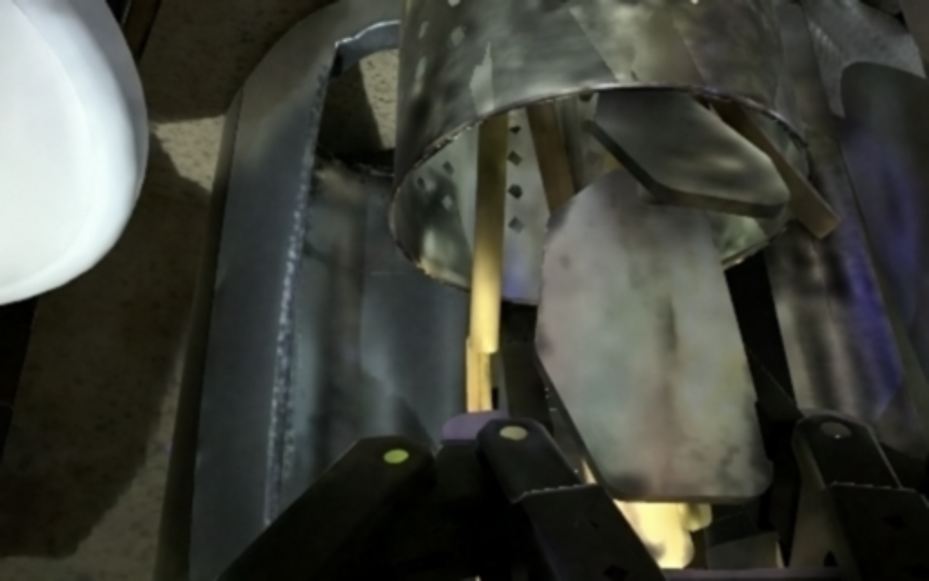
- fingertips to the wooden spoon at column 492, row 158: 11.3 cm
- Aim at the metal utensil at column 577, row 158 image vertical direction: up
